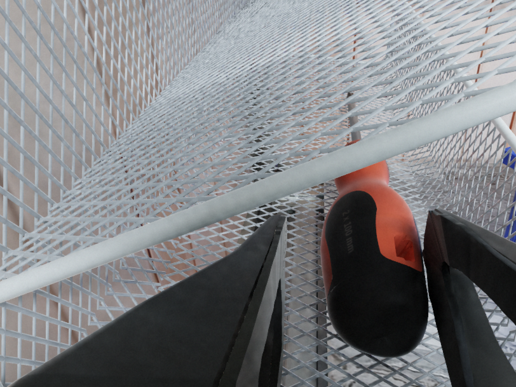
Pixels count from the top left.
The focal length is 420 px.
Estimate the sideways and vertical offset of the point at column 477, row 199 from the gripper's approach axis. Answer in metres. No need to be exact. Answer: right 0.15 m, down 0.15 m
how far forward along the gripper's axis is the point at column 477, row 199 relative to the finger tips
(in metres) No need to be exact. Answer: approximately 0.26 m
